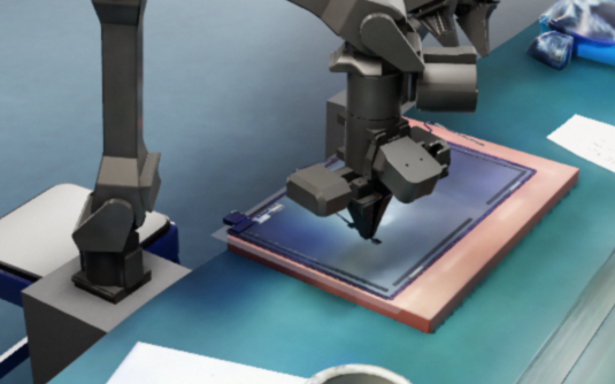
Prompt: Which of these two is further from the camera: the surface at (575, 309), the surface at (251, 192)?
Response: surface at (251, 192)

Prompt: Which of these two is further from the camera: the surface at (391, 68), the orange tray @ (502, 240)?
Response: orange tray @ (502, 240)

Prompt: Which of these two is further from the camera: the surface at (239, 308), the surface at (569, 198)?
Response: surface at (569, 198)

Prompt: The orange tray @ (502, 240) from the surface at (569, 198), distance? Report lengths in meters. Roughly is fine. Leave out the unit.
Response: 0.18

